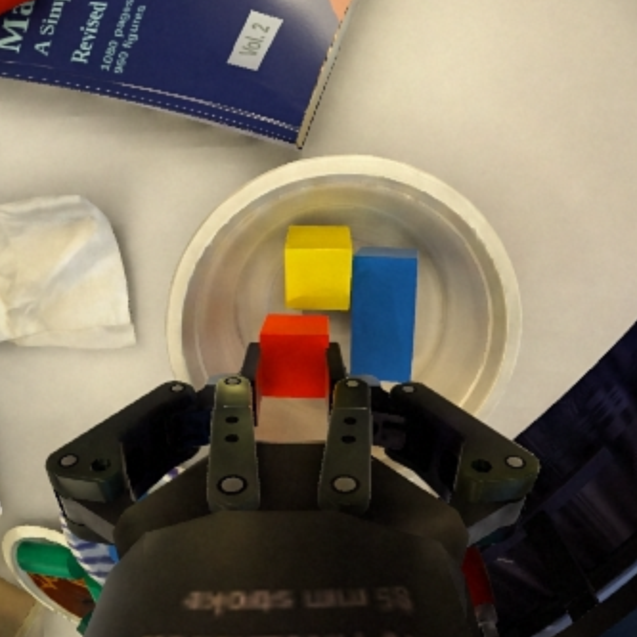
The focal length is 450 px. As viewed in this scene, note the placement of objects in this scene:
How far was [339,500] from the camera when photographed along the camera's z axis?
9.1 centimetres

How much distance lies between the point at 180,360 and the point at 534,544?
4.164 ft

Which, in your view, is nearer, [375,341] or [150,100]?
[150,100]

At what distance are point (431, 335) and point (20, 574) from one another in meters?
0.421

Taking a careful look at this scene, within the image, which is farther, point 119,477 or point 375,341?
point 375,341

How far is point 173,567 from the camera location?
5.4 cm

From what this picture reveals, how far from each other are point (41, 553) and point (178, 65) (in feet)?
1.201

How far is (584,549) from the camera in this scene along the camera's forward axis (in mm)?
1309

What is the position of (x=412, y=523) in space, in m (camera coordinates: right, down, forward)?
(0.021, 0.046, 0.092)

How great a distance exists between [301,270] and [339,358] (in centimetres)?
4.5

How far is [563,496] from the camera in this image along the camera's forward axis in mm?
1115

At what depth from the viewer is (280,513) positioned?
0.203 feet

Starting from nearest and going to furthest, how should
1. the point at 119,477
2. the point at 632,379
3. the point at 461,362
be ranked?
the point at 119,477, the point at 461,362, the point at 632,379

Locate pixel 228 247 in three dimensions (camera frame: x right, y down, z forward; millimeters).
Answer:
(-40, -31, 191)

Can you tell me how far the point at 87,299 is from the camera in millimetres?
231

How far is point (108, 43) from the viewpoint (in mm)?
157

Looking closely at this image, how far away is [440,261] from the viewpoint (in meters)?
0.211
